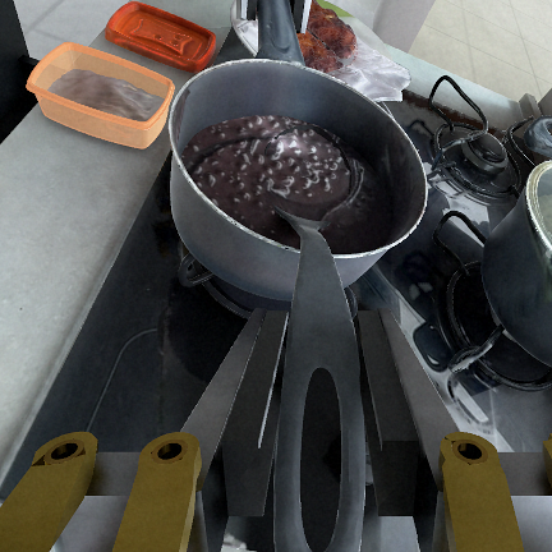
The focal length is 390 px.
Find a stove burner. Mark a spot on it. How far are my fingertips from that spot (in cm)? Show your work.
Where the fingertips would meet: pixel (322, 337), depth ≈ 14.5 cm
Stove burner: pixel (470, 153), depth ≈ 51.0 cm
Forward = object depth - fingertip depth = 51.0 - 14.5 = 36.5 cm
Right of the fingertips ≈ 19.0 cm
Down from the fingertips ≈ -18.0 cm
Total distance = sqrt(forward^2 + right^2 + down^2) = sqrt(36.5^2 + 19.0^2 + (-18.0)^2) = 44.9 cm
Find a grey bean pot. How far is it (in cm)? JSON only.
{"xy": [258, 256], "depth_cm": 21.5}
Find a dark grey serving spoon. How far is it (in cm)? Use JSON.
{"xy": [330, 316], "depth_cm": 14.9}
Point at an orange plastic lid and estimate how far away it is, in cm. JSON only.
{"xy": [141, 32], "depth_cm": 45.0}
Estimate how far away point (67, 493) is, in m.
0.060
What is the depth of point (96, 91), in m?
0.376
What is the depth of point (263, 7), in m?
0.306
